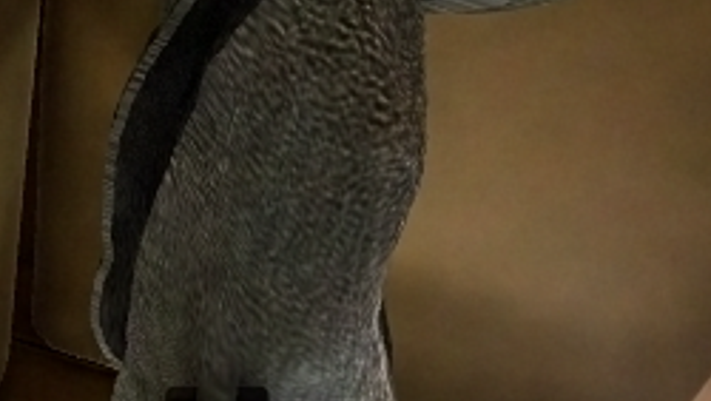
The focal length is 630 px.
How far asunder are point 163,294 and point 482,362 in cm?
35.4

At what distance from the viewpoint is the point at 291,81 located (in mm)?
144

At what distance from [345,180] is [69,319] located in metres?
0.414

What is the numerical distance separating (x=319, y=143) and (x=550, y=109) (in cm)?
25.7

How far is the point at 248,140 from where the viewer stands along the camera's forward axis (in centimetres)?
14.3

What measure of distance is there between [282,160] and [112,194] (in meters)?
0.093

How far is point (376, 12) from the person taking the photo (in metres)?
0.155

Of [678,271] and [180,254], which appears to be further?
[678,271]

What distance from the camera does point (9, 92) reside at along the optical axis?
297 mm

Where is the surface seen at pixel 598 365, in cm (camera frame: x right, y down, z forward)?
(15.7, 10.8, 48.3)

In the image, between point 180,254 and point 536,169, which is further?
point 536,169

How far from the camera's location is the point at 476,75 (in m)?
0.356

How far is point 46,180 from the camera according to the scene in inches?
16.34

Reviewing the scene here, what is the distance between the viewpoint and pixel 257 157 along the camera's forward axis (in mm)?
142

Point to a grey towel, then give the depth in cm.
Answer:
(268, 157), 14.2 cm

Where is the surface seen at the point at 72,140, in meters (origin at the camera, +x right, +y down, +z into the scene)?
(-0.187, -0.038, 0.390)

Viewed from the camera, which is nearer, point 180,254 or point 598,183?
point 180,254

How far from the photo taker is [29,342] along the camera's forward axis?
0.504 meters
